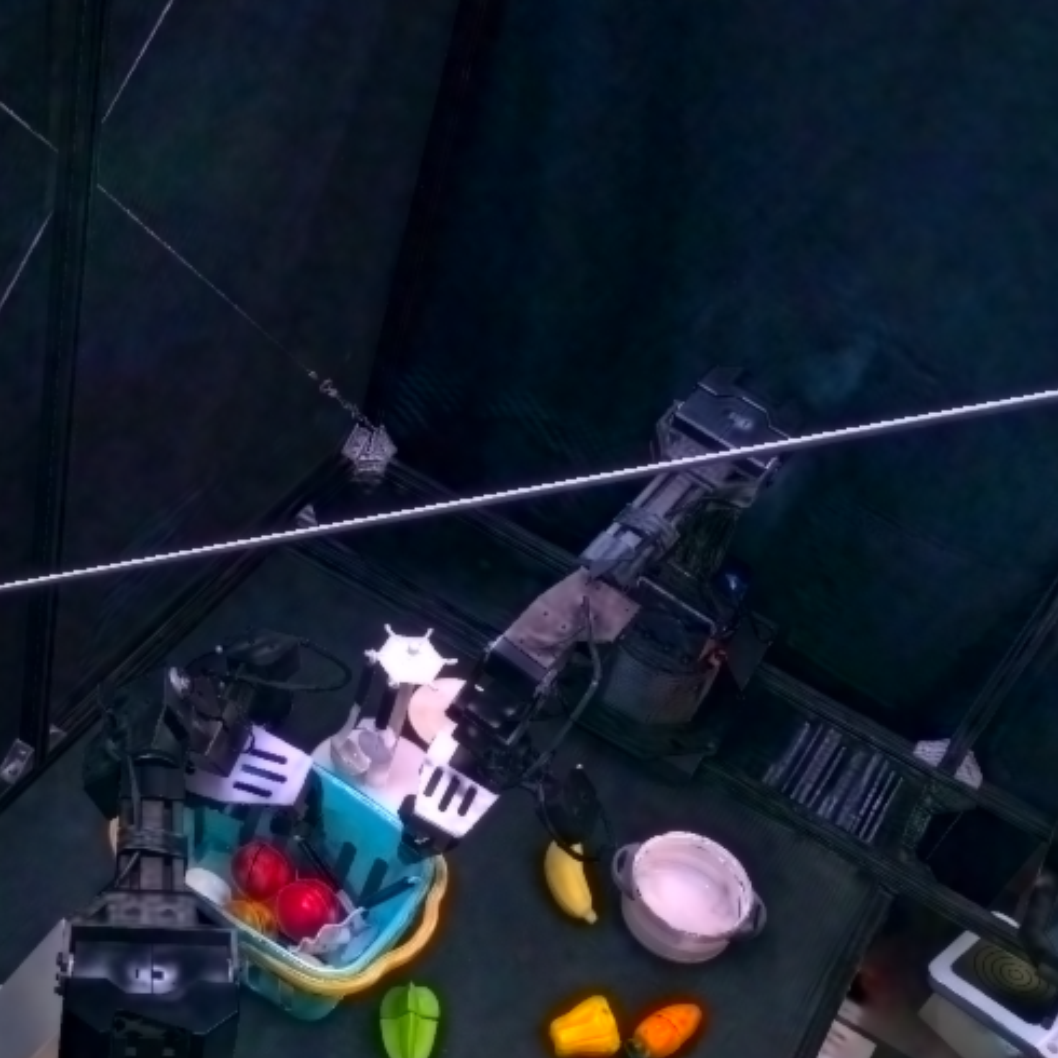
- how wide the white pot at (663, 892) is? Answer in metres. Reply in plain English.
- 0.13 m, roughly.
